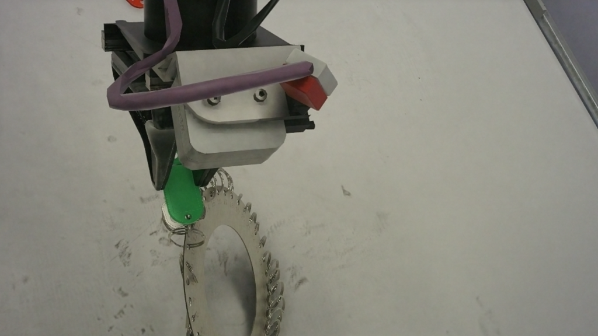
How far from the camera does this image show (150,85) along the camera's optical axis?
418 millimetres

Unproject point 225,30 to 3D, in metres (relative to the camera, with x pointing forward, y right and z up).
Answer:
(0.439, -0.036, 0.067)

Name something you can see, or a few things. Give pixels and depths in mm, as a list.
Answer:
- grey round keyring [229, 207]: 634 mm

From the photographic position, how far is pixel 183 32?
1.429ft

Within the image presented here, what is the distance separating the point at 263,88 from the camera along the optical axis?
0.38m

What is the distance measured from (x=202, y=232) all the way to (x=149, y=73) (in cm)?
15.8

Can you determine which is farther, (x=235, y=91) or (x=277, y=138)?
(x=277, y=138)

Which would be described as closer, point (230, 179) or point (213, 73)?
point (213, 73)

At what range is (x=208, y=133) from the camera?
0.37m

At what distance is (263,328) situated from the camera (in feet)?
2.16

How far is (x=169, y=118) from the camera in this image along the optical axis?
1.378 feet

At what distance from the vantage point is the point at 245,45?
444 mm

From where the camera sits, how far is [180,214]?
0.53 metres

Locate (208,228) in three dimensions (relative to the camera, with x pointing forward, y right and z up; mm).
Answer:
(597, -60, -41)

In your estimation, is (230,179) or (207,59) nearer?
(207,59)

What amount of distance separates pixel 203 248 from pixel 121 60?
15.8 centimetres

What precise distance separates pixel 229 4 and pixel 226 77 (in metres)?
0.12
